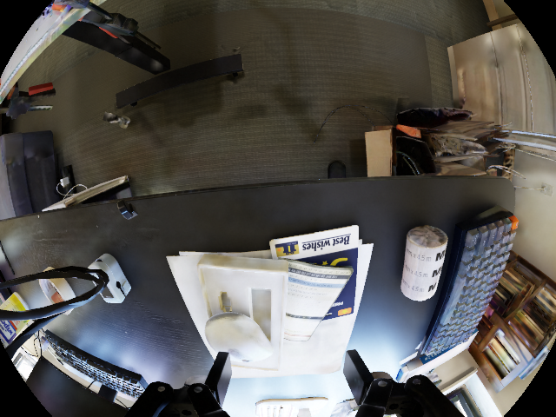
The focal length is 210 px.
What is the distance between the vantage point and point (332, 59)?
0.75m

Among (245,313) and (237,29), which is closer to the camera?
(245,313)

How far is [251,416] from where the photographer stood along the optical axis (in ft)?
1.36

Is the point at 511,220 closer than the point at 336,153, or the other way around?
the point at 511,220

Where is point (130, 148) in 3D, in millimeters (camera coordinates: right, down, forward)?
(-726, -293, 839)

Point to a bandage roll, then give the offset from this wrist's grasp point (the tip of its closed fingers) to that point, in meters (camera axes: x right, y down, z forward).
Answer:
(428, 260), offset (0.149, -0.052, 0.050)

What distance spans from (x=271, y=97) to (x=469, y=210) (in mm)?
813

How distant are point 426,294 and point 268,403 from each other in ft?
1.43

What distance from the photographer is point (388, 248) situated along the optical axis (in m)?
0.22

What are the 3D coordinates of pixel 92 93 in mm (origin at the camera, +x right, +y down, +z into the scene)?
(-1011, -628, 712)

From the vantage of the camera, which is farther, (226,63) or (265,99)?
(265,99)

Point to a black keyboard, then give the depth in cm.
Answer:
(135,382), 30.0 cm

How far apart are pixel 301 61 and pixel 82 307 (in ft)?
3.52

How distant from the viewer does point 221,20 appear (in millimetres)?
664

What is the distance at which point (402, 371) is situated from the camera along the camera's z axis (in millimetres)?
326

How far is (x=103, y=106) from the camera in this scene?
2.456 feet

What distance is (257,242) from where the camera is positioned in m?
0.21

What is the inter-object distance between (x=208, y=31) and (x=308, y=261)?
1.03 metres

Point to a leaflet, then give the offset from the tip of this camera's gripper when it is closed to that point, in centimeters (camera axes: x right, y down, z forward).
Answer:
(321, 245), offset (3.8, -6.8, 8.5)

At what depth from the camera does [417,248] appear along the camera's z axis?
18.2 centimetres
